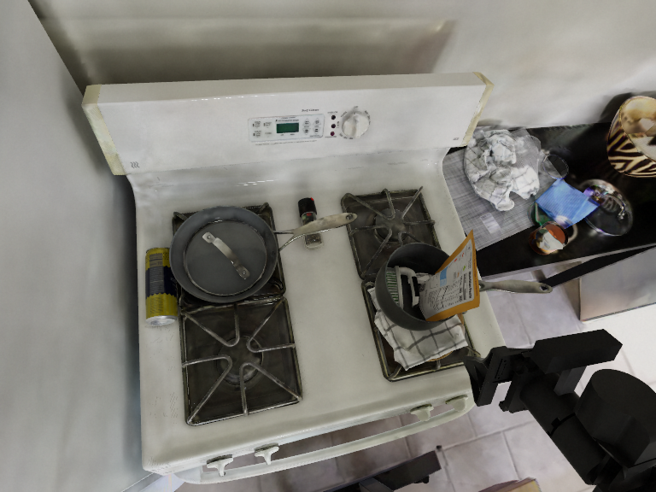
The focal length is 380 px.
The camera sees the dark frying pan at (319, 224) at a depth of 30.0in.
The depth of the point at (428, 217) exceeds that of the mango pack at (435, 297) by 9.0in.
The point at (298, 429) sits 27.7in from the camera.
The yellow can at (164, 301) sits 28.0in from the camera.
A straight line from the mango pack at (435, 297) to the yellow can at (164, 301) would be 20.2in long.
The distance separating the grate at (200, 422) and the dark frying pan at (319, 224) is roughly 17.0in.
